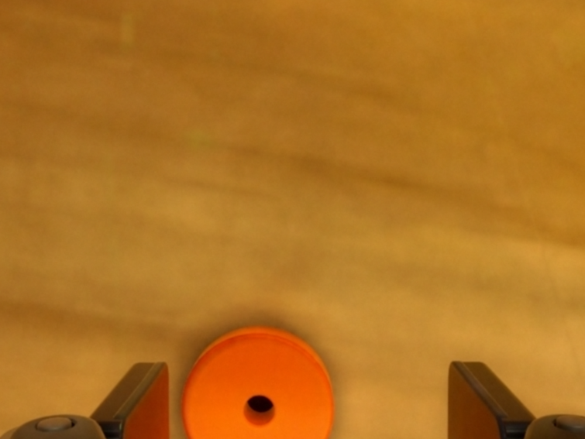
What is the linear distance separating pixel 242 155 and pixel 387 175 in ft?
0.12

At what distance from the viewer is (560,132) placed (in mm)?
188

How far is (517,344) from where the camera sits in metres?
0.19

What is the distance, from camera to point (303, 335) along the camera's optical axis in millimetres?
192

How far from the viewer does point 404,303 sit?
19.1 cm

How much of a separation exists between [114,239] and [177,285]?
2.0 cm

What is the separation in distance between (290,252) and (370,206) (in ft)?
0.08

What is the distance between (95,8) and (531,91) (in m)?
0.11

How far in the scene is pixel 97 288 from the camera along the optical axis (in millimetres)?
192

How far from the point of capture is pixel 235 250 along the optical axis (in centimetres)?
19.1

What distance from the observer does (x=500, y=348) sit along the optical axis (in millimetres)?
191

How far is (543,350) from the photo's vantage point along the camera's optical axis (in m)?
0.19

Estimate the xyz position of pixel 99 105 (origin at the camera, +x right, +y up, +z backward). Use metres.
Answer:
(-0.049, 0.029, -0.189)

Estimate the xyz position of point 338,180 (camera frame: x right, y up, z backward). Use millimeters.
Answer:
(12, 10, -189)
